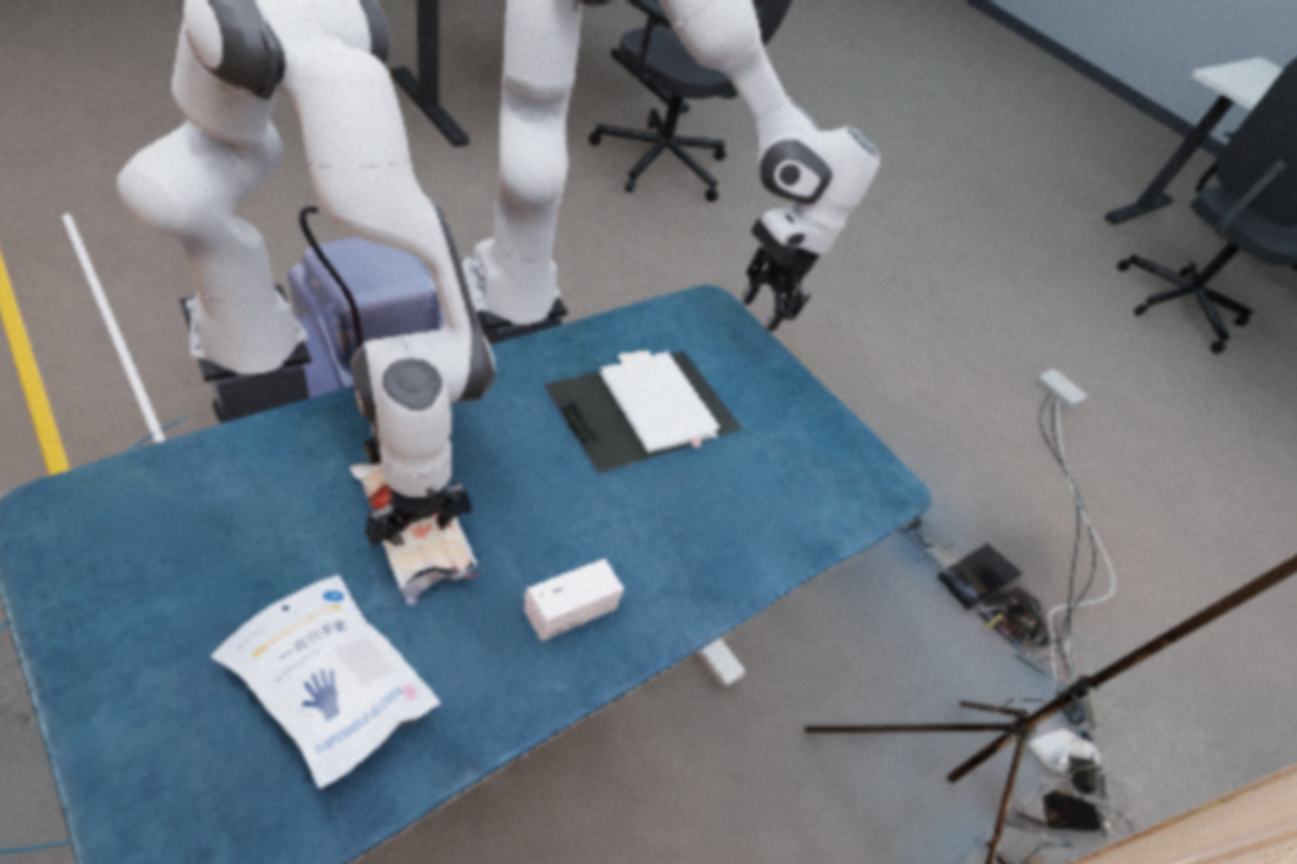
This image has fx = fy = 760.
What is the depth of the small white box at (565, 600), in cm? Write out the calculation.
Physical span ≈ 13.7 cm
Edges: (529, 617), (616, 579)
Span in the image = √((616 - 529)² + (617 - 579)²) = 95 px
Distance = focal length · physical span / span in the image = 760 · 13.7 / 95 = 109.6 cm
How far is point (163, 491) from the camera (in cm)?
113.3
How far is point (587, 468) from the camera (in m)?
1.330
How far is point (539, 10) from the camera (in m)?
1.080
